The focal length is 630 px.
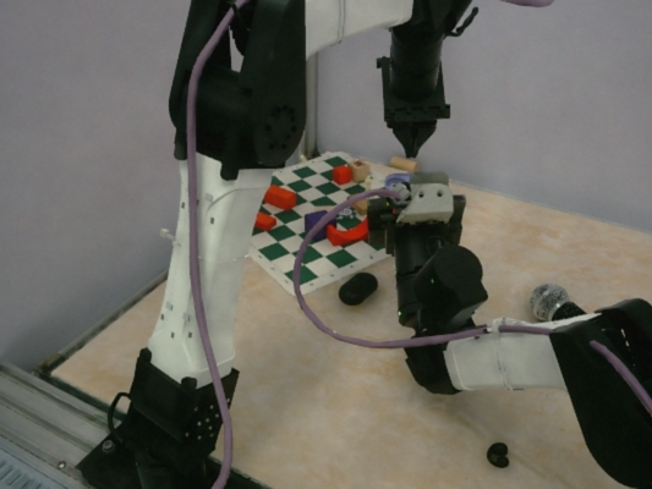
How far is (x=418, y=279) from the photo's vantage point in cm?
68.7

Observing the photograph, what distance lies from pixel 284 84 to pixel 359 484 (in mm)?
413

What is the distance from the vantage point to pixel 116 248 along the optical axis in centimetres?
91.6

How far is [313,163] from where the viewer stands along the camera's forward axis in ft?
4.03

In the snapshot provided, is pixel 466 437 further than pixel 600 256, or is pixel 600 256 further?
pixel 600 256

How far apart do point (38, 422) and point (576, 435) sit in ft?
1.99

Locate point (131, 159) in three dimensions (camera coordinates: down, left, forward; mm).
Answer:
(-121, 276, 890)

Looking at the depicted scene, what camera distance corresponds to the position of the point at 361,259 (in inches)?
38.01

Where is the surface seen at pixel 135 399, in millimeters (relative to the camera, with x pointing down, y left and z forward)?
(140, 172, 566)

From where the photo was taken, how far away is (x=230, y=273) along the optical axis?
527 mm

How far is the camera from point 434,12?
62.7cm

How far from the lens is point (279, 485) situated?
64.4 cm

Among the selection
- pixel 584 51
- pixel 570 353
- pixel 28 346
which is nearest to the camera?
pixel 570 353

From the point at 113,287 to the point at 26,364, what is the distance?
0.16 metres

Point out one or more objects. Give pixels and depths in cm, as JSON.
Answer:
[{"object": "long red block", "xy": [284, 197], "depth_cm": 106.9}, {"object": "black charging case", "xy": [356, 295], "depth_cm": 86.4}]

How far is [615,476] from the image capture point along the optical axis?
0.48 metres

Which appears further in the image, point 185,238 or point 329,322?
point 329,322

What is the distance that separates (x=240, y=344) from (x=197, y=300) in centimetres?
32.4
